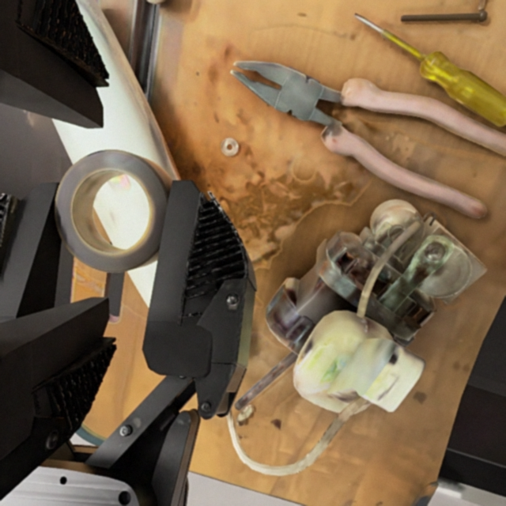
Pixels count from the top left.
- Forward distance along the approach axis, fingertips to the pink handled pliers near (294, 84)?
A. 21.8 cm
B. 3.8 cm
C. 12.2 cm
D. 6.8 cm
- C
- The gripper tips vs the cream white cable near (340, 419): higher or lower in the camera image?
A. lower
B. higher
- B
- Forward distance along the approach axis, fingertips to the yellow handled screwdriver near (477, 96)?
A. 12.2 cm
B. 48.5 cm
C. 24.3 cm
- A
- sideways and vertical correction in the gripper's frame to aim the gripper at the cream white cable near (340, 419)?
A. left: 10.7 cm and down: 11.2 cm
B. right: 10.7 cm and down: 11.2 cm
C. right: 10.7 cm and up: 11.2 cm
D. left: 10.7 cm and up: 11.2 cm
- B
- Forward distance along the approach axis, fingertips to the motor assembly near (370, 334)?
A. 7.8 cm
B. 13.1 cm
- A
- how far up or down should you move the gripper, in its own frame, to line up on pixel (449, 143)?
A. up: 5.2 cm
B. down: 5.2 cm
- A
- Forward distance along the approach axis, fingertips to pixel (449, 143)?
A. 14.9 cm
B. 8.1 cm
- A
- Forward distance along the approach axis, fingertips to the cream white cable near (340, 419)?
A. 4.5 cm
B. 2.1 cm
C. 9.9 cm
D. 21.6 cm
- A
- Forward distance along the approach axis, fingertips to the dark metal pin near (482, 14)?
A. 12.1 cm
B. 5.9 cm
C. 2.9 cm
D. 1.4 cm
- A
